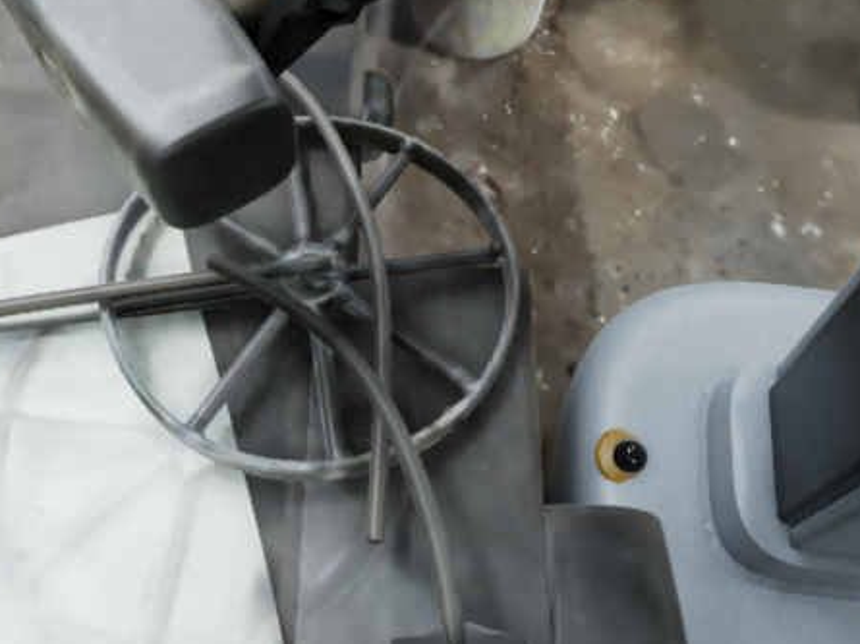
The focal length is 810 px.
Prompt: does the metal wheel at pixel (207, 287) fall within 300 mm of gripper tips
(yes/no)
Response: yes

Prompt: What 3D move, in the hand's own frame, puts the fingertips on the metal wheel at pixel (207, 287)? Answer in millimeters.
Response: 85 left, 101 up, 73 forward

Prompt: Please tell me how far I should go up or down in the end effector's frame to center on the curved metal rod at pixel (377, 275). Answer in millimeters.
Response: 105 up

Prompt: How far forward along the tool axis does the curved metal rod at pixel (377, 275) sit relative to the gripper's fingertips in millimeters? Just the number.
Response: 75

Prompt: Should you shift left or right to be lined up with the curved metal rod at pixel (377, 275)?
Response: left

